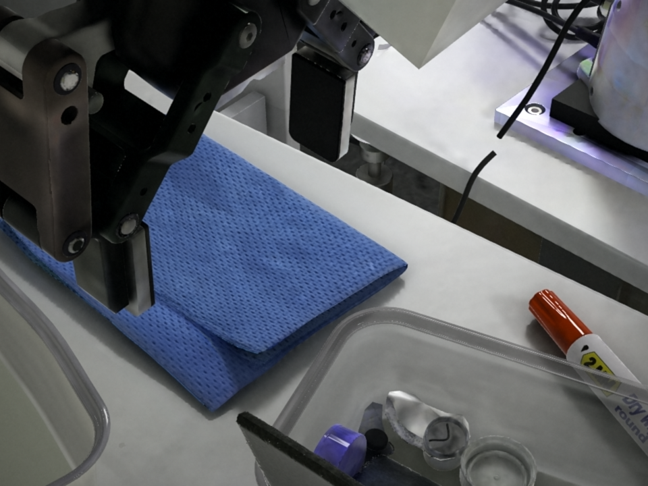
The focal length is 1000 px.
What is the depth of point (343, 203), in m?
0.58
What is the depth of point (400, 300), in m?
0.52
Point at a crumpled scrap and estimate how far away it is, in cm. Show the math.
Location: (421, 418)
Edges: (386, 417), (465, 448)
Apparent size = sqrt((465 - 386)**2 + (448 - 417)**2) = 85 px
Physical size ~ 3.7 cm
Depth = focal length * physical size / apparent size = 1000 * 3.7 / 85 = 43.5 cm
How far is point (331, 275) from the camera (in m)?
0.51
